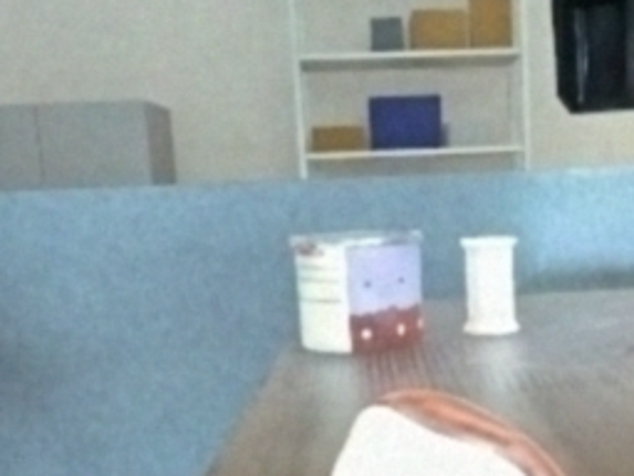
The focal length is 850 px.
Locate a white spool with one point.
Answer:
(494, 264)

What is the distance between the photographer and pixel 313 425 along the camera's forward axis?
296 mm

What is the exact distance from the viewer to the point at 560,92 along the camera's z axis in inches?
9.19

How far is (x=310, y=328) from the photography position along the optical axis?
42.9cm

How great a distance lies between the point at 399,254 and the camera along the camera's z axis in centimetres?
41.9
